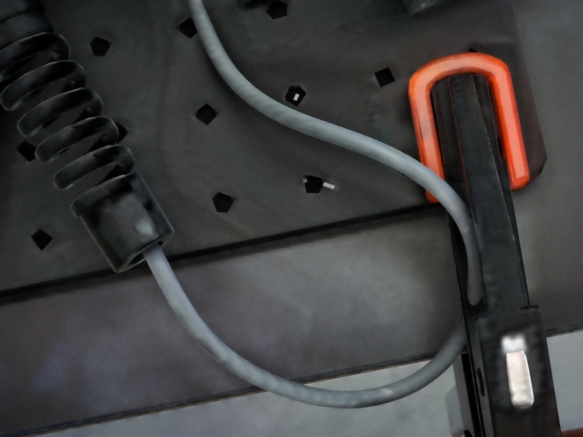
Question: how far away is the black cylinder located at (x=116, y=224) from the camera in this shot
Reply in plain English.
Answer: Looking through the camera, the black cylinder located at (x=116, y=224) is about 367 mm away.

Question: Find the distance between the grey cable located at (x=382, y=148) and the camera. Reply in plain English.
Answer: The grey cable located at (x=382, y=148) has a depth from the camera of 381 mm.

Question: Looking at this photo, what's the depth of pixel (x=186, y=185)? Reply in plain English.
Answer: The depth of pixel (x=186, y=185) is 411 mm.

